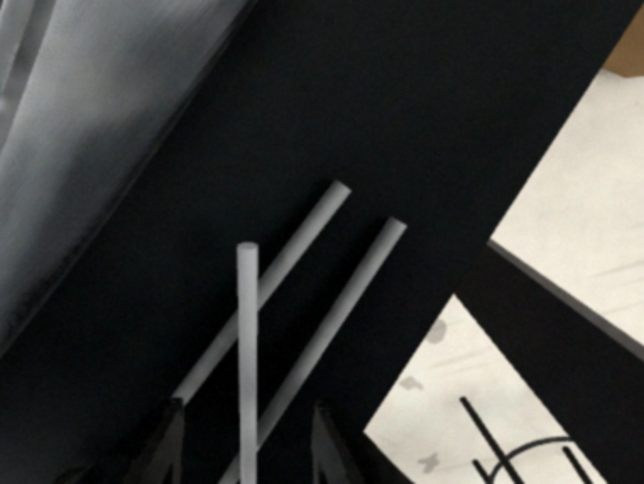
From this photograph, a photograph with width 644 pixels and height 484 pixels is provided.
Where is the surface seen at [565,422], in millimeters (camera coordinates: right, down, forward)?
(136, 105, 235)

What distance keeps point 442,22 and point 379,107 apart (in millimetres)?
19

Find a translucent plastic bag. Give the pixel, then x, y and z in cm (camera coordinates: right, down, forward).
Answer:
(81,153), at (-3.7, -1.3, 5.2)

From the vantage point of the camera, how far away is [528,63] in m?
0.09

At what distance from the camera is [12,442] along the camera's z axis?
11.4 centimetres

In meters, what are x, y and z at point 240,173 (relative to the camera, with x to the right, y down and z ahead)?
(-0.021, -0.016, 0.088)

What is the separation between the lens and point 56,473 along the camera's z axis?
0.392 ft

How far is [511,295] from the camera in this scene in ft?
1.06

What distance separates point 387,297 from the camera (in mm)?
102

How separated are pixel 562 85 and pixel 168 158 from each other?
87 millimetres

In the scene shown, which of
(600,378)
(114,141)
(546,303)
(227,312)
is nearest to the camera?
(114,141)

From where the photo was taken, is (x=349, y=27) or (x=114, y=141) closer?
(x=114, y=141)

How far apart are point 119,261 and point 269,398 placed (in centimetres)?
6.1

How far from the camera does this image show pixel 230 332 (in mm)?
92

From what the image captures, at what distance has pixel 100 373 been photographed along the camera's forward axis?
10.6 cm

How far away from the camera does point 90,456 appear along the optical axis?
117 mm

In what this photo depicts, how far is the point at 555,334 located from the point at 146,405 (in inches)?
10.31

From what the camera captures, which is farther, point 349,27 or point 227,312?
point 227,312
